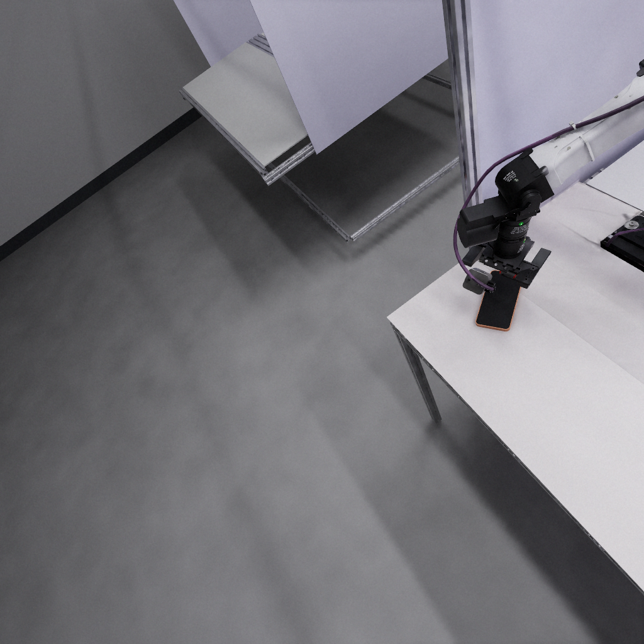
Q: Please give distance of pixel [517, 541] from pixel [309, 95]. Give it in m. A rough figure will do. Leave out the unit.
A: 1.7
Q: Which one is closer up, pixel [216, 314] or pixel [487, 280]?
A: pixel [487, 280]
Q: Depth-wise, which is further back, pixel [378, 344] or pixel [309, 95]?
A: pixel [378, 344]
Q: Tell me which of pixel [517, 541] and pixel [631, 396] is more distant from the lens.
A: pixel [517, 541]
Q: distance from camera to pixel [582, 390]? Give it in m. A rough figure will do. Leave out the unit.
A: 0.8
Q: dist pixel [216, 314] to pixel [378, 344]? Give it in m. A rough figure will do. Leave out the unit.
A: 1.0
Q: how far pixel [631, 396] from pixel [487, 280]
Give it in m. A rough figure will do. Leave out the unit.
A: 0.3
